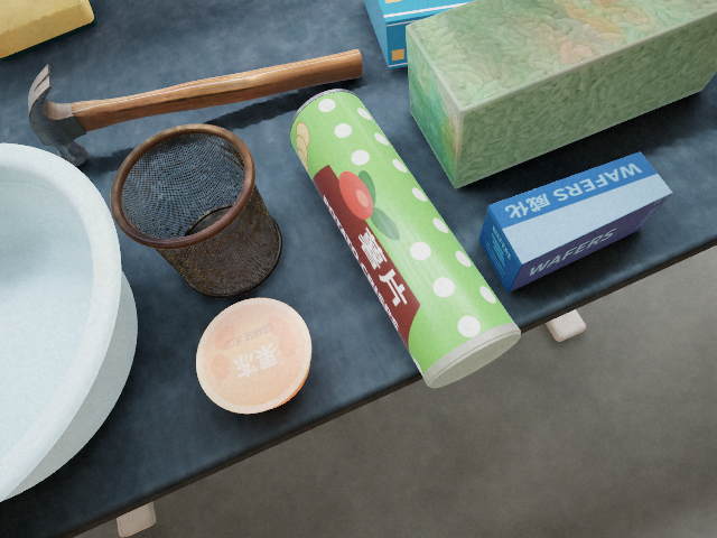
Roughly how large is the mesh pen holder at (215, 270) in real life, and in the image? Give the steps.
Real size ≈ 13.2 cm
Opposite edges: (135, 148), (277, 263)
Size in the image = √((277 - 135)² + (263 - 148)²) = 183 px
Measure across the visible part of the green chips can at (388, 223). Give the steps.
Real size ≈ 6.5 cm
Opposite edges: (349, 247), (428, 200)
Size in the image = √((428 - 349)² + (247 - 200)²) = 92 px
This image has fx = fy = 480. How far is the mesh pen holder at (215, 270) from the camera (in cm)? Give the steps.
Depth = focal length · real size / size in the image = 480 · 13.2 / 183 = 34.6 cm
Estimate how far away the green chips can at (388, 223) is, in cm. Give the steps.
Depth = focal length · real size / size in the image = 480 · 6.5 / 92 = 33.9 cm
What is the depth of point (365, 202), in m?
0.330
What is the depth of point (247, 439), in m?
0.336
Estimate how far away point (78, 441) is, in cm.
30.7
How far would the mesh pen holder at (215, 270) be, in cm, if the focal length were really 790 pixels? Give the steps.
Depth = focal length · real size / size in the image = 790 · 13.2 / 183 = 57.0 cm
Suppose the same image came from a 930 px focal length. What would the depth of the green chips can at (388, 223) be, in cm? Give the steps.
Depth = focal length · real size / size in the image = 930 · 6.5 / 92 = 65.7 cm
